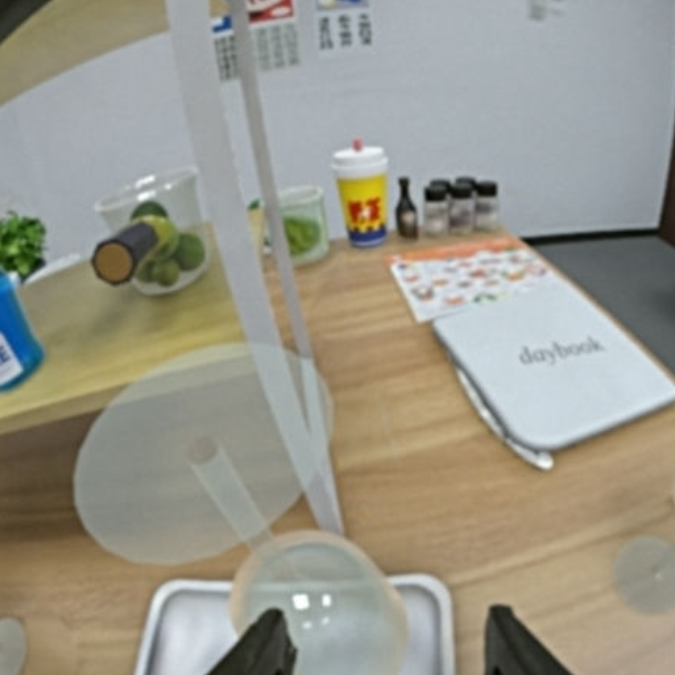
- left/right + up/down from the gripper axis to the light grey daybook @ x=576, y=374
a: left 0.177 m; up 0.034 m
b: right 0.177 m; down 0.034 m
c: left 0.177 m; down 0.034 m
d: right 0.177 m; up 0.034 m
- b
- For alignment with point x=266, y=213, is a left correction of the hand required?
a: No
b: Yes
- b
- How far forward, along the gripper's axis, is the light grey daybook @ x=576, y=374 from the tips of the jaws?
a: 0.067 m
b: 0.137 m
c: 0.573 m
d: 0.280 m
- d
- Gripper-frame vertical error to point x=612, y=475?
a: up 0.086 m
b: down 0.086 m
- b
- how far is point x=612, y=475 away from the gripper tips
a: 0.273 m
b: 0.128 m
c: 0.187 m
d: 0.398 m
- a
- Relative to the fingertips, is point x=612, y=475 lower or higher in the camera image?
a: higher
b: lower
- a
